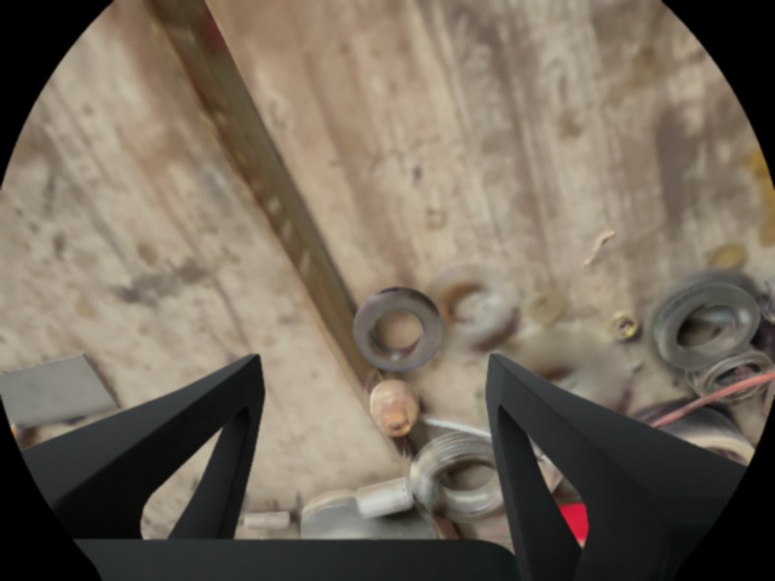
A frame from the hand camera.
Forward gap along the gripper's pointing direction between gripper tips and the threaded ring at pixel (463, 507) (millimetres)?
25
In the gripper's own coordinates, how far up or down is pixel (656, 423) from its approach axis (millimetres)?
37 down
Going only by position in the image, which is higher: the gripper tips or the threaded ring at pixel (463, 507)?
the gripper tips
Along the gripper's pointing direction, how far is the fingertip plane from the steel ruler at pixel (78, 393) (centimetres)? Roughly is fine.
3
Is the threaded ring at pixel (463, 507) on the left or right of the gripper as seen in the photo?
right
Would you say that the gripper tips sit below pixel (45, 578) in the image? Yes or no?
no
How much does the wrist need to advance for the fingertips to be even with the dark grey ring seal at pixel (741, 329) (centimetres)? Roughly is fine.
3
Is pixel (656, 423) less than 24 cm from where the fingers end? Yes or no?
yes
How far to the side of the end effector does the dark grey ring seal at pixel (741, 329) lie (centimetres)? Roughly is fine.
12 right
